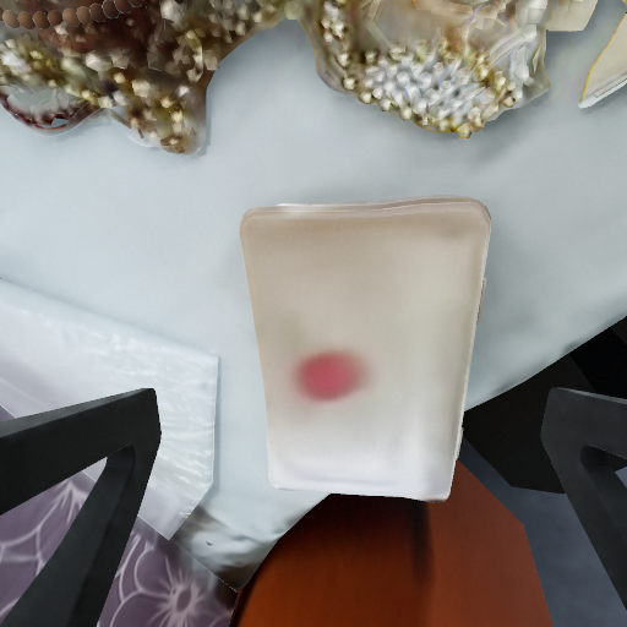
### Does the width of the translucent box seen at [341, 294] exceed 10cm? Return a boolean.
false

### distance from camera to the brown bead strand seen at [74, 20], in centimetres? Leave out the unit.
12.4

